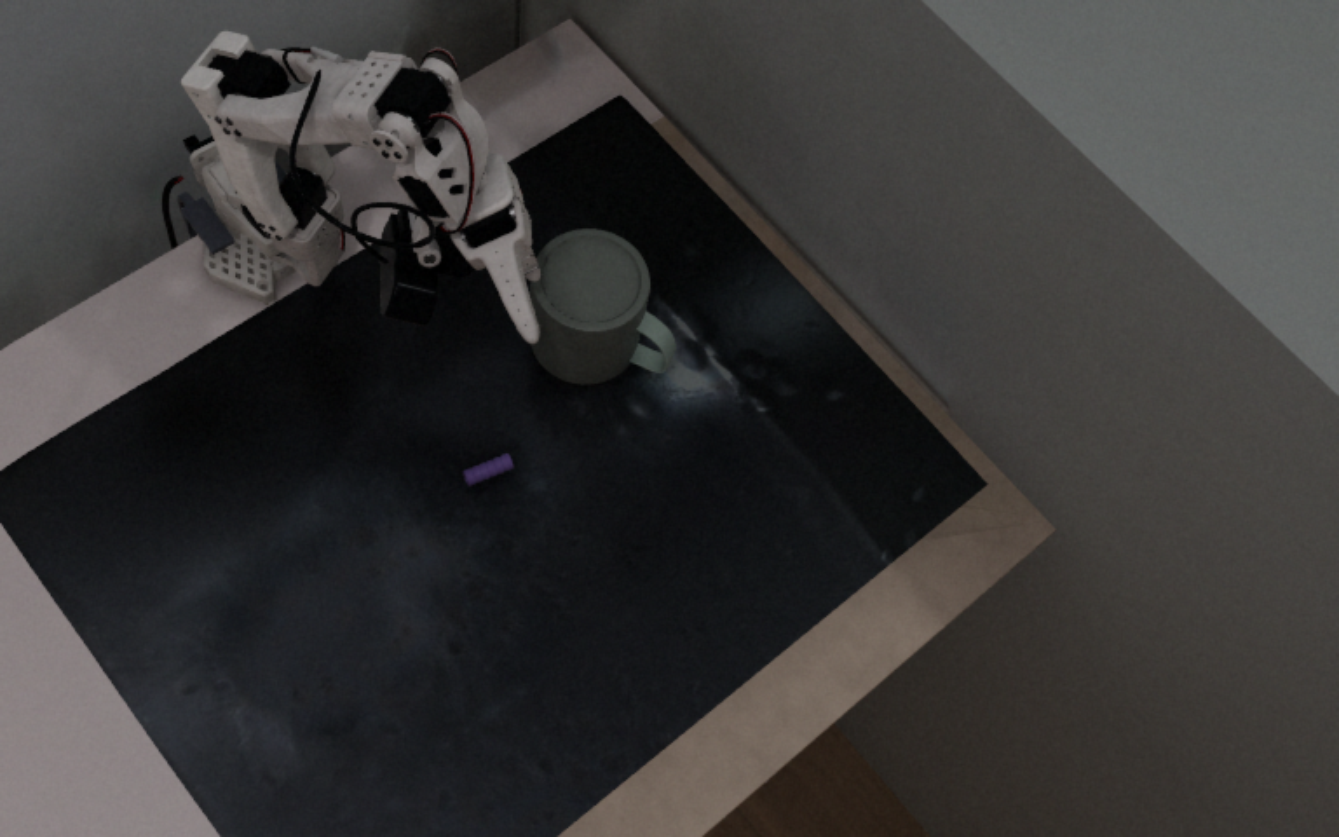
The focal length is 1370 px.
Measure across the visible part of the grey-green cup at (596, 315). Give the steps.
Actual size ≈ 12.3 cm
Opposite edges: (578, 230), (610, 381)
Apparent size = √((610 − 578)² + (381 − 230)²) = 154 px
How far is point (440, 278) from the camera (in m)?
1.096
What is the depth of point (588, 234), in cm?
101.5
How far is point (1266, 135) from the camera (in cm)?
83.2
